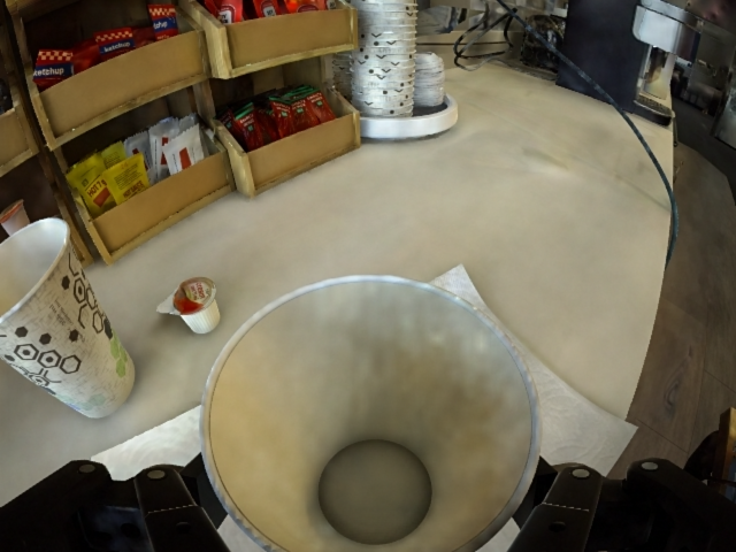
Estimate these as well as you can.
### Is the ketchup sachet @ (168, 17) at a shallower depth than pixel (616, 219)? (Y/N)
Y

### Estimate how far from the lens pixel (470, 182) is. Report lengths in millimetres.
385 mm

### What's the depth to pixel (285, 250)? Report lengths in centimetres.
30.3 cm

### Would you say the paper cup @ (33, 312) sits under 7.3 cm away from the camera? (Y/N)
N

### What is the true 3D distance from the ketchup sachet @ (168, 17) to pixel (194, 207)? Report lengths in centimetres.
19.7 cm

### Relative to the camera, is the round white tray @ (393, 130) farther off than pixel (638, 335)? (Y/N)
Y

